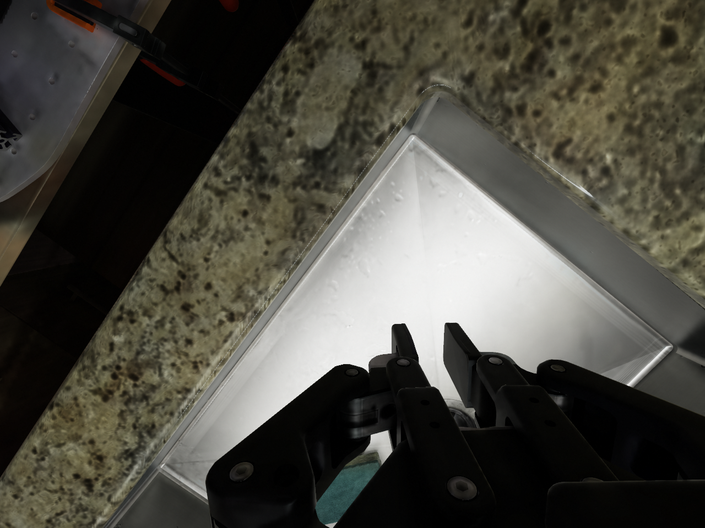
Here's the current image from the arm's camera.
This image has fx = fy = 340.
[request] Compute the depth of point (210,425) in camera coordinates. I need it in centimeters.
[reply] 43.7 cm
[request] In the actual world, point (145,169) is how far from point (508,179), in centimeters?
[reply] 115.0 cm
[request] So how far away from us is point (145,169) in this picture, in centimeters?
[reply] 109.1 cm
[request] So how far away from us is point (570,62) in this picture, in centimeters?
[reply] 20.8 cm
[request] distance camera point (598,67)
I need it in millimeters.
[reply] 208 mm
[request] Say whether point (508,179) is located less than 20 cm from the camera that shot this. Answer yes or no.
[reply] No
